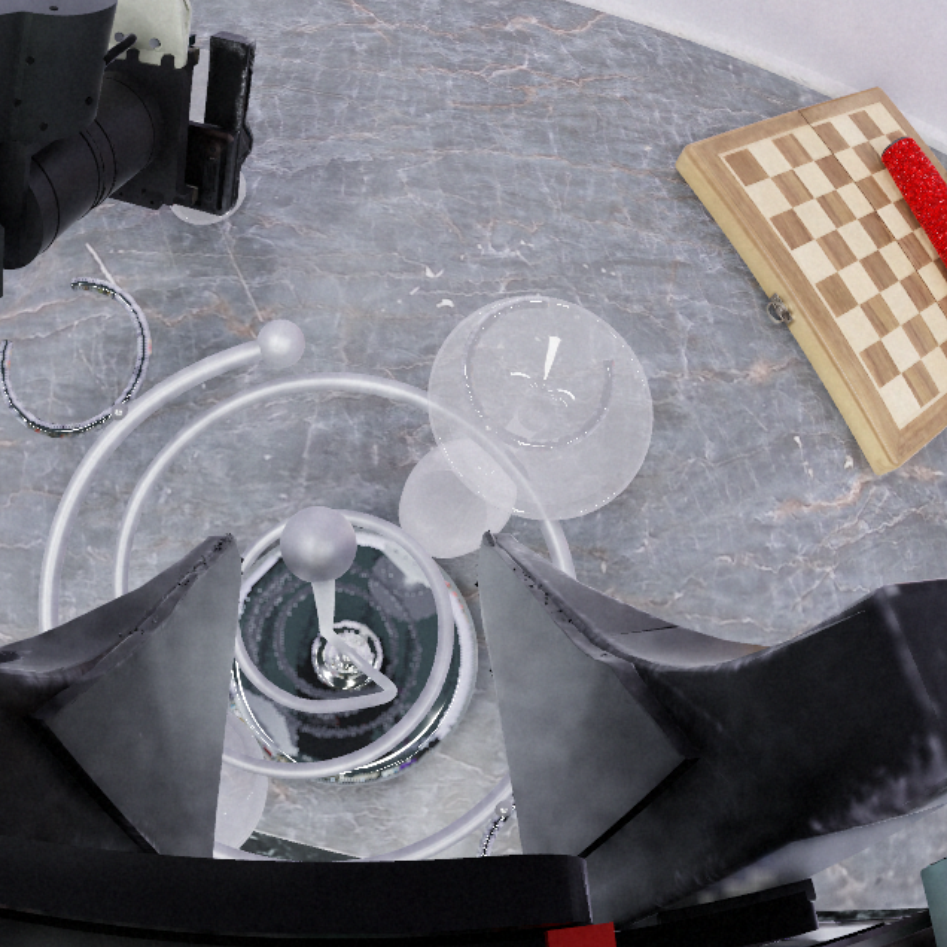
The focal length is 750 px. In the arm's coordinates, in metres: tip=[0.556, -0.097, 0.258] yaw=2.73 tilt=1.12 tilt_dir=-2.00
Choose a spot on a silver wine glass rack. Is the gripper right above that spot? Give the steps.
Silver wine glass rack: pixel (371, 632)
Where the gripper would land: (347, 619)
Offset right in the image ~ 0.013 m
Offset up in the image ~ -0.007 m
Image right, in the arm's axes = (cos(yaw), sin(yaw)) = (cos(2.73), sin(2.73)) = (-0.916, 0.400)
Image up, in the arm's axes = (-sin(yaw), cos(yaw)) = (-0.400, -0.916)
Move = offset right * image right + offset up * image up = 0.013 * (-0.916, 0.400) + (-0.007) * (-0.400, -0.916) = (-0.009, 0.012) m
Target = tip + move = (0.556, -0.097) + (-0.009, 0.012) = (0.547, -0.085) m
Distance to move = sqrt((-0.009)**2 + 0.012**2) = 0.015 m
Lined up (within 0.02 m)? 0.015 < 0.02, so yes
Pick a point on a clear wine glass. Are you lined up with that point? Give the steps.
Clear wine glass: pixel (529, 381)
Where the gripper would land: (347, 619)
Offset right in the image ~ 0.053 m
Offset up in the image ~ 0.054 m
Image right, in the arm's axes = (cos(yaw), sin(yaw)) = (cos(2.73), sin(2.73)) = (-0.916, 0.400)
Image up, in the arm's axes = (-sin(yaw), cos(yaw)) = (-0.400, -0.916)
Move = offset right * image right + offset up * image up = 0.053 * (-0.916, 0.400) + 0.054 * (-0.400, -0.916) = (-0.070, -0.028) m
Target = tip + move = (0.556, -0.097) + (-0.070, -0.028) = (0.486, -0.125) m
Distance to move = sqrt((-0.070)**2 + (-0.028)**2) = 0.075 m
Lined up (within 0.02 m)? 0.075 >= 0.02, so no
